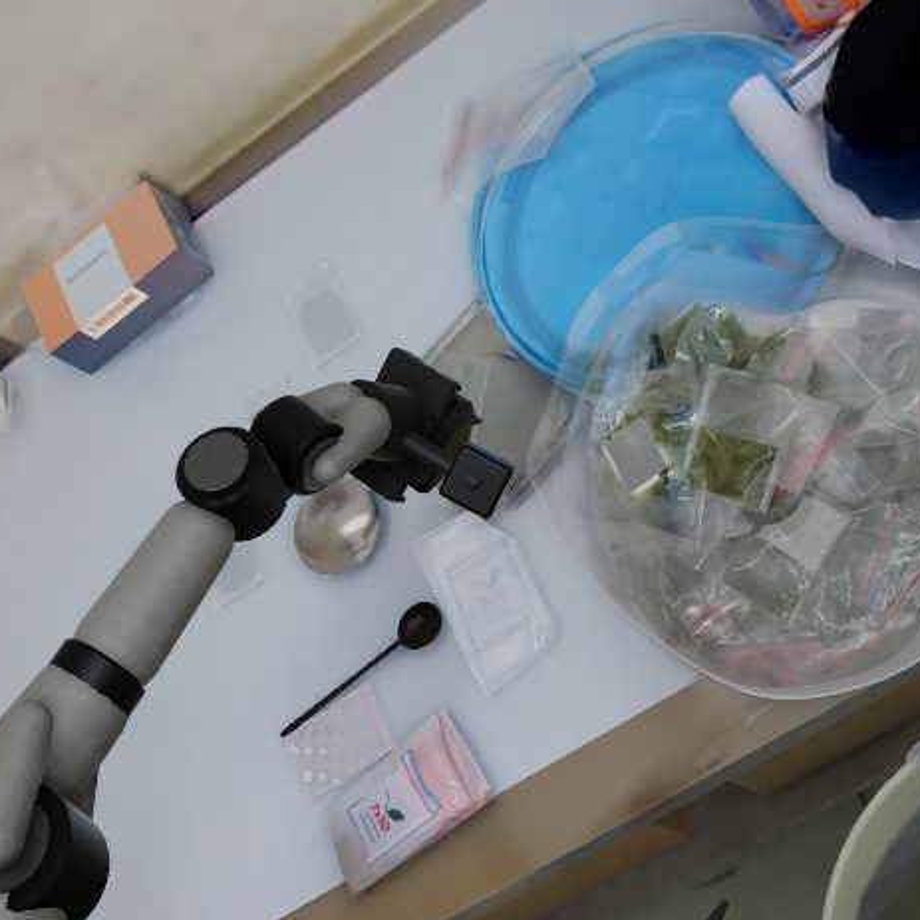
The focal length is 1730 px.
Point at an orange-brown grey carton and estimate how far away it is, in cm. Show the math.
Location: (122, 273)
Opposite edges: (43, 339), (190, 219)
Size in pixels = √((190 - 43)² + (339 - 219)²) = 190 px
Physical size ≈ 19.1 cm
Depth = focal length × physical size / size in pixels = 1730 × 19.1 / 190 = 173.9 cm
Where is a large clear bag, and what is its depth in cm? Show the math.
Location: (877, 517)
Opposite edges: (757, 221), (757, 694)
Size in pixels = 694 - 221 = 473 px
Physical size ≈ 33.1 cm
Depth = focal length × physical size / size in pixels = 1730 × 33.1 / 473 = 121.1 cm
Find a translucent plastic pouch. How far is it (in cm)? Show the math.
Location: (501, 626)
Opposite edges: (451, 519), (525, 667)
Size in pixels = √((525 - 451)² + (667 - 519)²) = 165 px
Physical size ≈ 14.5 cm
Depth = focal length × physical size / size in pixels = 1730 × 14.5 / 165 = 152.0 cm
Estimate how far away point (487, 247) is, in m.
1.524
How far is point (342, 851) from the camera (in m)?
1.438
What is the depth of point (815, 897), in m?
2.019
